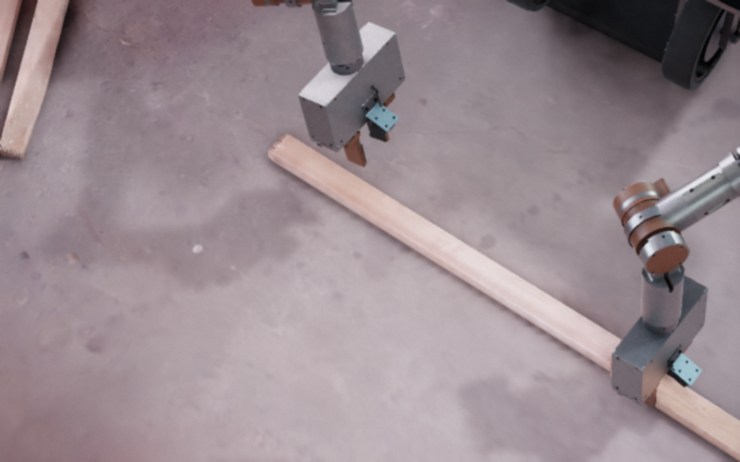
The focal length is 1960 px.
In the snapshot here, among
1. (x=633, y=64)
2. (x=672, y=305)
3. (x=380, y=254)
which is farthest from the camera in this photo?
(x=633, y=64)

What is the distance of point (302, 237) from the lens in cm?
260.5

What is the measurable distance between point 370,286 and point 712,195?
53.1 centimetres

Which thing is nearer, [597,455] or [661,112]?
[597,455]

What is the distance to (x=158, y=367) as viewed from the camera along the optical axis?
2.50 m

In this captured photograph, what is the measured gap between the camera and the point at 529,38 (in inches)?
109.56

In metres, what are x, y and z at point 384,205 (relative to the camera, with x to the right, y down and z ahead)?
(0.020, -0.034, 2.612)

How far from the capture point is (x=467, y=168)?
2.66 meters

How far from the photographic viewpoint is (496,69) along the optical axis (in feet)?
9.03

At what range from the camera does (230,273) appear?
2.57m

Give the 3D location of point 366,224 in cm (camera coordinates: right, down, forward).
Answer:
(-0.5, -0.8, 261.5)

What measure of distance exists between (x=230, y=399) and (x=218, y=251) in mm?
223

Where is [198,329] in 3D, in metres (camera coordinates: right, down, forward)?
(-0.221, 0.128, 2.529)

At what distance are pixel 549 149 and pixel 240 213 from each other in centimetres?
43.3

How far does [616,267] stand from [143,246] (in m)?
0.63

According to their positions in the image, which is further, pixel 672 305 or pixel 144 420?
pixel 144 420

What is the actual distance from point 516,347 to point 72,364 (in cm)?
57.0

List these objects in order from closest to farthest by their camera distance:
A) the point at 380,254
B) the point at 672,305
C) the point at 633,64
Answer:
the point at 672,305 → the point at 380,254 → the point at 633,64

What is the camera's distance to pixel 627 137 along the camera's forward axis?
2.69 metres

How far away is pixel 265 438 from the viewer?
96.25 inches

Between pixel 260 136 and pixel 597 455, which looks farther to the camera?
pixel 260 136

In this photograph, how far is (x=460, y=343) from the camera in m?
2.52

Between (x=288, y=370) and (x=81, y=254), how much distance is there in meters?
0.33
